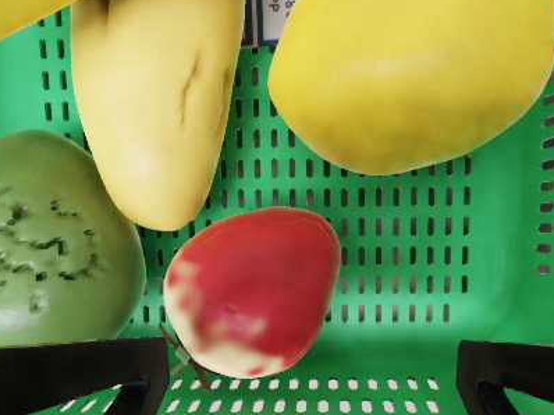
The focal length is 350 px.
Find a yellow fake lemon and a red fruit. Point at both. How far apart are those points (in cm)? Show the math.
Yellow fake lemon: pixel (421, 0), depth ≈ 7.8 cm
Red fruit: pixel (259, 319), depth ≈ 9.8 cm
Offset across the image ≈ 8.4 cm
Depth offset = 9.8 - 7.8 = 2.0 cm
Straight-line distance = √(offset across the image² + depth offset²) = √(8.4² + 2.0²) = 8.6 cm
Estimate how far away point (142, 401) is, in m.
0.078
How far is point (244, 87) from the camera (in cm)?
13.8
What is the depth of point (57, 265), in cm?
9.8
